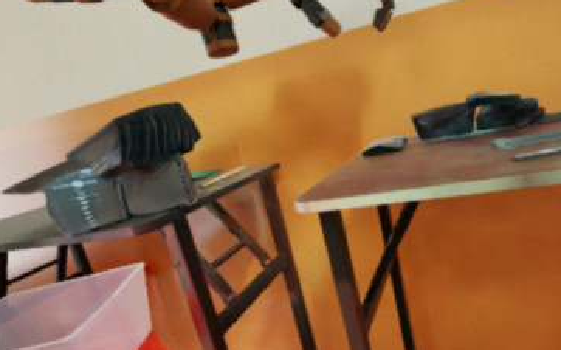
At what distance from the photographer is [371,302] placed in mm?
618

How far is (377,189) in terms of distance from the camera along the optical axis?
1.425 ft

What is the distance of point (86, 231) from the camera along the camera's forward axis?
0.63 m

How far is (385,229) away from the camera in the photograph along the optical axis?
0.84 meters

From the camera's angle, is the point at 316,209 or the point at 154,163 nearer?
the point at 316,209

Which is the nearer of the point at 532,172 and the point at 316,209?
the point at 532,172

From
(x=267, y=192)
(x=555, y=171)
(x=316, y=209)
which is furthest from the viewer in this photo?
(x=267, y=192)

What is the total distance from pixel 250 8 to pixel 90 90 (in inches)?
23.37

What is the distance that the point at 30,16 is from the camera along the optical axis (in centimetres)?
128.3

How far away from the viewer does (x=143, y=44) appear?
113.3cm

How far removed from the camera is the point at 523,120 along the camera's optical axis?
615 mm

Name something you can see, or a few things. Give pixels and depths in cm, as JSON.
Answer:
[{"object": "translucent plastic box", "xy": [70, 346], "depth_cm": 60.4}]

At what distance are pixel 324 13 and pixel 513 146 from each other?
378 mm

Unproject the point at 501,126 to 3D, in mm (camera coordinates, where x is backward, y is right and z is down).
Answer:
(-652, 425, -94)

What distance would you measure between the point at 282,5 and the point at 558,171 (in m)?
0.77

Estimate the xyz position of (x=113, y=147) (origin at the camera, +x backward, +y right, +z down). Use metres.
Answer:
(-0.607, -0.239, -0.038)

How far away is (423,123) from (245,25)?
0.53m

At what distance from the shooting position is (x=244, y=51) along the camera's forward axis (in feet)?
3.30
